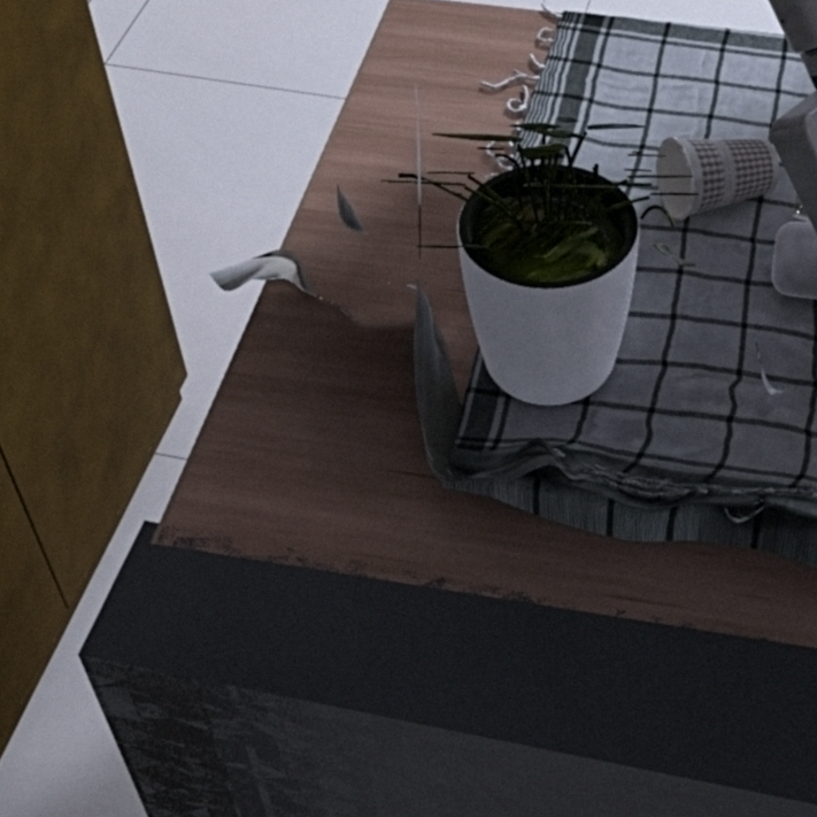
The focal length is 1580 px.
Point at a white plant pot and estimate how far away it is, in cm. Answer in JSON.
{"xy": [525, 224], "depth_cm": 124.0}
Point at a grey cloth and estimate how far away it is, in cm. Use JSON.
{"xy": [431, 409], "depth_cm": 124.6}
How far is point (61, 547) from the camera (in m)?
1.918
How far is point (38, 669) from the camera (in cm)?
195.5
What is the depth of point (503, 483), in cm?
122.6
